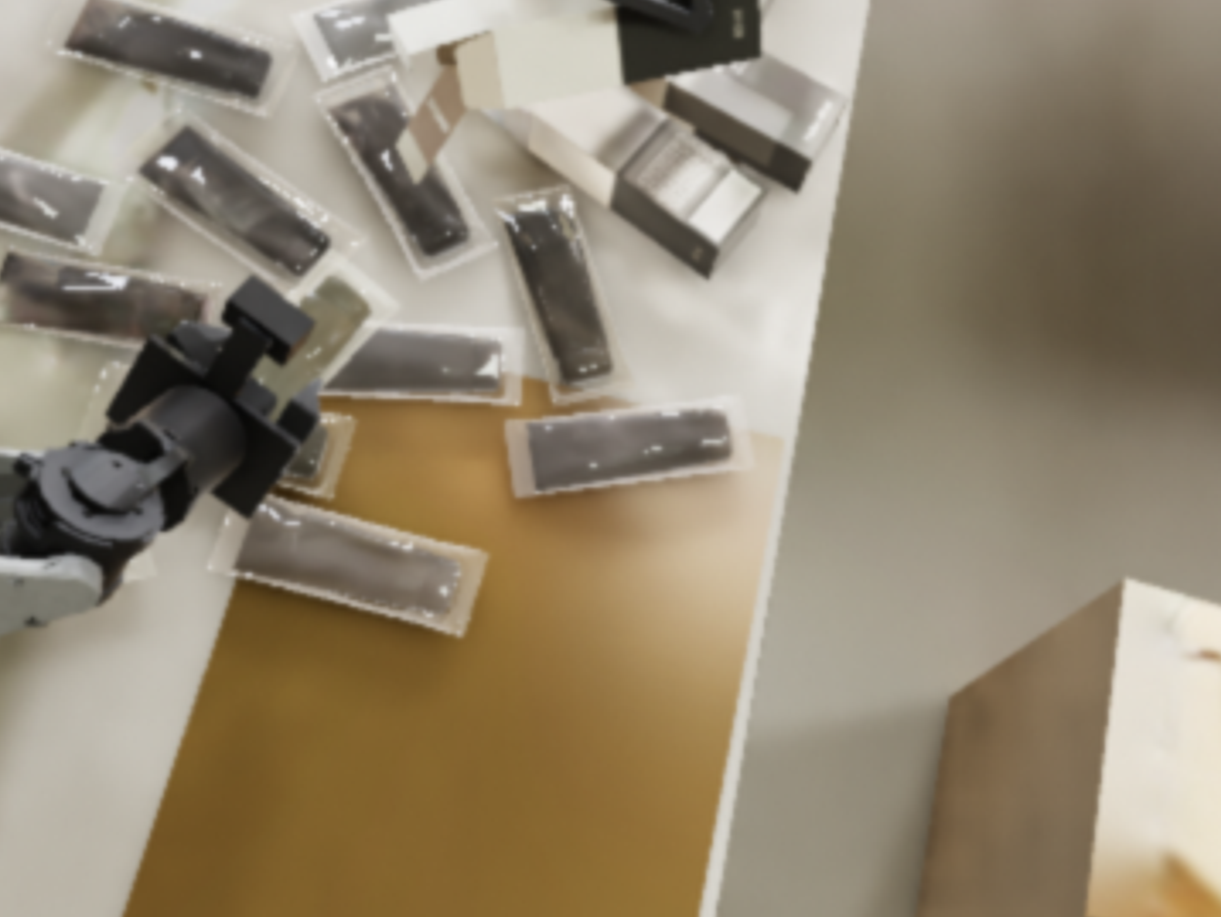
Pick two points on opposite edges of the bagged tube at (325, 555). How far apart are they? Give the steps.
True size ≈ 17.0 cm
Edge pixels: (221, 528), (477, 595)
Size in pixels = sqrt((477 - 221)^2 + (595 - 528)^2) = 265 px
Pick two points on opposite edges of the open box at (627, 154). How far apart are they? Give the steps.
True size ≈ 7.8 cm
Edge pixels: (596, 197), (661, 109)
Size in pixels = sqrt((661 - 596)^2 + (197 - 109)^2) = 109 px
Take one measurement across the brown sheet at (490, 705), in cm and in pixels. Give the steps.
True size ≈ 33.6 cm
Edge pixels: (211, 655), (729, 748)
Size in pixels = sqrt((729 - 211)^2 + (748 - 655)^2) = 526 px
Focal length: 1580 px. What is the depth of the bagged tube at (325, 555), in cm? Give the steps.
Depth = focal length * true size / size in pixels = 1580 * 17.0 / 265 = 101.4 cm
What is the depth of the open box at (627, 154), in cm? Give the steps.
Depth = focal length * true size / size in pixels = 1580 * 7.8 / 109 = 113.1 cm
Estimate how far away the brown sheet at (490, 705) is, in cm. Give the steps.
Depth = focal length * true size / size in pixels = 1580 * 33.6 / 526 = 100.9 cm
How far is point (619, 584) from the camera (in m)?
1.06
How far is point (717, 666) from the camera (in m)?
1.06
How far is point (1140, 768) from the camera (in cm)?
132.0
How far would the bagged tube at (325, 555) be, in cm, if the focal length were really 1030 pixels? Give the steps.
Depth = focal length * true size / size in pixels = 1030 * 17.0 / 265 = 66.1 cm
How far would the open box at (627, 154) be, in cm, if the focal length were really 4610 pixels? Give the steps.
Depth = focal length * true size / size in pixels = 4610 * 7.8 / 109 = 329.9 cm
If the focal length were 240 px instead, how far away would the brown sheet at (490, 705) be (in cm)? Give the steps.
Depth = focal length * true size / size in pixels = 240 * 33.6 / 526 = 15.3 cm
